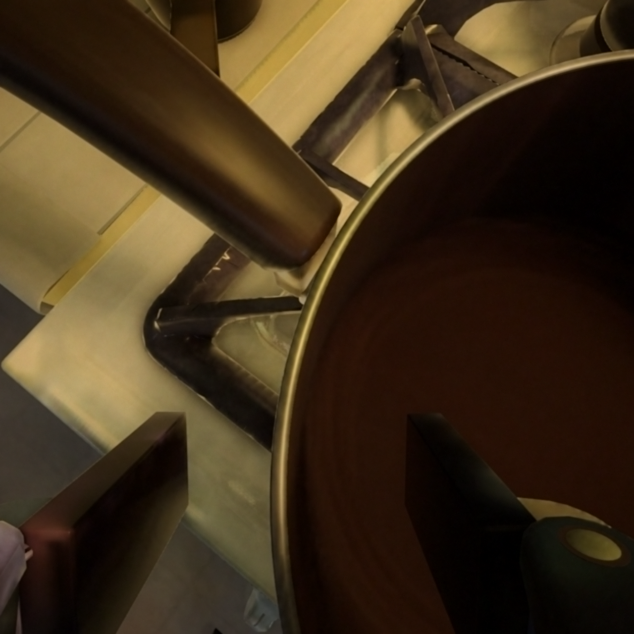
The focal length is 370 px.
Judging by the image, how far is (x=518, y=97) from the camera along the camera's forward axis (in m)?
0.085

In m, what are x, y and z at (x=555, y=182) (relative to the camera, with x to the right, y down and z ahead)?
(0.083, -0.047, 0.128)

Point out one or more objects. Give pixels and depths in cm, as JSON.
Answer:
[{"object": "burner grate", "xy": [217, 263], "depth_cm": 18.2}]

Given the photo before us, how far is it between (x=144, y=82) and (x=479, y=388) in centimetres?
14.5

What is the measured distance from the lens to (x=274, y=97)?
0.214 meters

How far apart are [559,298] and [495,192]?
61 millimetres

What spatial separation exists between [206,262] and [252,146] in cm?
12.2

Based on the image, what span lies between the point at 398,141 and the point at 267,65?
0.308 feet

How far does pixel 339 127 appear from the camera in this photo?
20.3 centimetres

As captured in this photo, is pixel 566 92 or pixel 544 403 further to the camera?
pixel 544 403

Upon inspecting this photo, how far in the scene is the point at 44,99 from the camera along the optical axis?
0.204ft

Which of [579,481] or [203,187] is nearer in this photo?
[203,187]

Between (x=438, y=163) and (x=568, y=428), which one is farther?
(x=568, y=428)

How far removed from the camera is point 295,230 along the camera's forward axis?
7.3 cm

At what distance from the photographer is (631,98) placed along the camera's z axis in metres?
0.095

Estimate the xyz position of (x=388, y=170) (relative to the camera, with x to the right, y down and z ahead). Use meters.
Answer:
(0.015, -0.030, 0.075)

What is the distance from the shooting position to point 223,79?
8.26 inches

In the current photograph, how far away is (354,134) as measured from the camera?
211 millimetres
